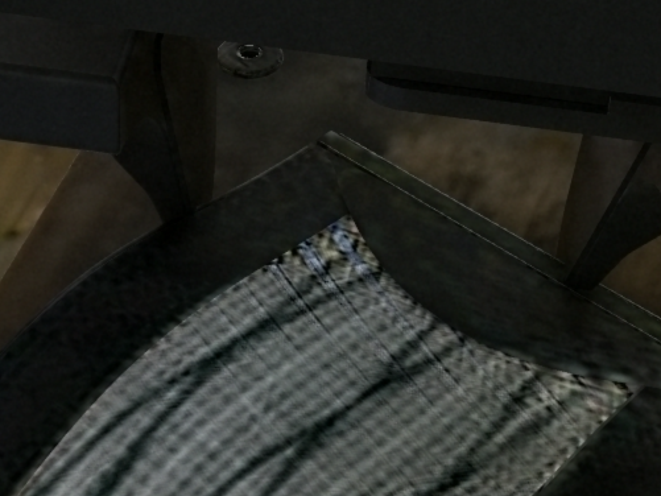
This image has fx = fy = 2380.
The spot at pixel (487,91) or the spot at pixel (595,149): which one is nearer the camera? The spot at pixel (487,91)
How far is the spot at pixel (66,33) from where the picture was taken? Roughly 29.9 centimeters
Camera distance of the spot at pixel (335,194)? Roughly 39.4 centimeters
What's the camera depth reading for the spot at pixel (393,294)? Roughly 37.4 centimeters
Which sits further from the lens, the spot at pixel (614,318) or the spot at pixel (651,145)? The spot at pixel (614,318)
What is the true 3D distance from the spot at pixel (614,318) to the spot at pixel (487,91)? Roughly 10.4 centimeters
